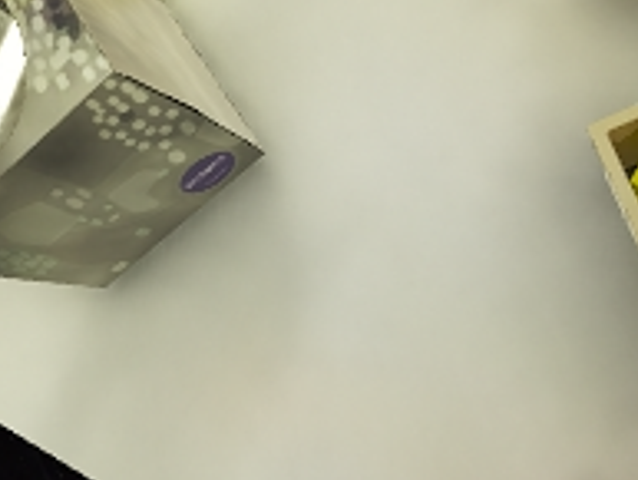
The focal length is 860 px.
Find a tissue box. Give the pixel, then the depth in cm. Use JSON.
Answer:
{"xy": [21, 107], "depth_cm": 30.8}

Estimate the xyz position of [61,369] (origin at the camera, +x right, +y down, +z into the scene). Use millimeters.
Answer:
(-137, 68, 442)

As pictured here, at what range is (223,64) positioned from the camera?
43.5cm

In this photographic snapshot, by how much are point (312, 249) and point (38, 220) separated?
12.6 centimetres

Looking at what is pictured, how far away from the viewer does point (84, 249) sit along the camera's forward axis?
1.283 feet

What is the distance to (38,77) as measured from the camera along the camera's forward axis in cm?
30.7

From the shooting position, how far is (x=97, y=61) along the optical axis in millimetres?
299

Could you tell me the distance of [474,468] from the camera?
359 millimetres

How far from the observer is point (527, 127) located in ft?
1.224

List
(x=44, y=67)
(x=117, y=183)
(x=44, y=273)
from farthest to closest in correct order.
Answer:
(x=44, y=273) → (x=117, y=183) → (x=44, y=67)

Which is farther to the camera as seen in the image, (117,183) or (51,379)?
(51,379)

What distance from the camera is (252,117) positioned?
0.424 meters

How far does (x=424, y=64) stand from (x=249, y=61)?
0.090 m

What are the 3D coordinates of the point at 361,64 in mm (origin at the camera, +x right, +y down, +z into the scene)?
(19, -83, 406)

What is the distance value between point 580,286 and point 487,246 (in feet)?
0.130

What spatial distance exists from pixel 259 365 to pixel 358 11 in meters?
0.174

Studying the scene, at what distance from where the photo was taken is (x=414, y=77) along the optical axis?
0.395 m

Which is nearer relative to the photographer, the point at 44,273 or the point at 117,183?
the point at 117,183
